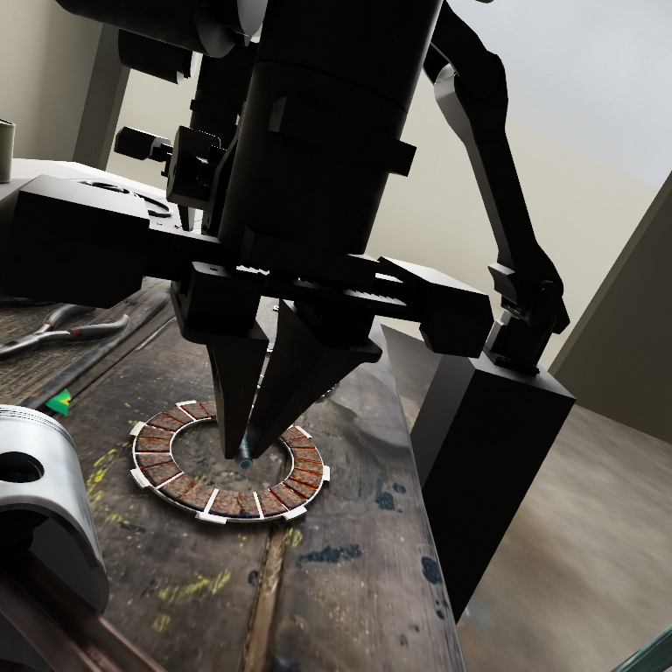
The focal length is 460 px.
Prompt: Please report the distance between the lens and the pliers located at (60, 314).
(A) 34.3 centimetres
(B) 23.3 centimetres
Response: A

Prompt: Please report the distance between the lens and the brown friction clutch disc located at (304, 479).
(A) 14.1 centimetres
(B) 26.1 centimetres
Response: B

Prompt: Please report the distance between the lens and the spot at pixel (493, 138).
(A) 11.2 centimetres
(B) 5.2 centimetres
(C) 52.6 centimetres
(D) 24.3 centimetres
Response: C

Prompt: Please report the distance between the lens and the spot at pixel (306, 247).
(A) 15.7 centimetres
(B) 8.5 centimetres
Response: A

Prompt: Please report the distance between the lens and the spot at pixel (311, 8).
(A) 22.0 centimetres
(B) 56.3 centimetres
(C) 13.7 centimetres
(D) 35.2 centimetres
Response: C

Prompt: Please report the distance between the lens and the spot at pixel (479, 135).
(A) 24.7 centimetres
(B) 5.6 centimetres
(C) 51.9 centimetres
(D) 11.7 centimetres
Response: C

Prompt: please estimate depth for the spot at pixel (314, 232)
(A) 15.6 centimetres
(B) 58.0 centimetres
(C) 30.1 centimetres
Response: A

